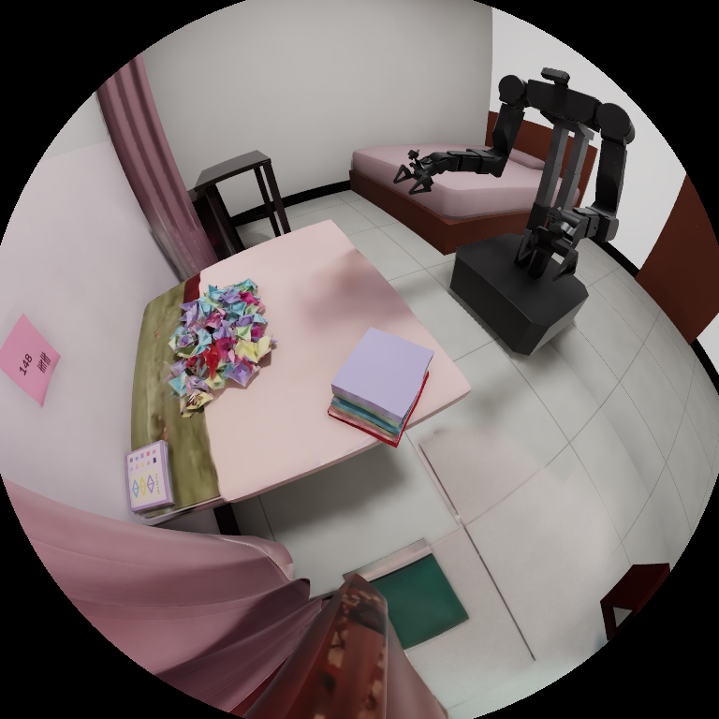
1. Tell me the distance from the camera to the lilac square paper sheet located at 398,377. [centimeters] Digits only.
43.3
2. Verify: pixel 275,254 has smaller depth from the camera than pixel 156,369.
No
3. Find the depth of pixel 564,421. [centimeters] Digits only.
88.0
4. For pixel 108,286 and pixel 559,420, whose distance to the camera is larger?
pixel 559,420
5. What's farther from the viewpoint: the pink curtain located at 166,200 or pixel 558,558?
pink curtain located at 166,200
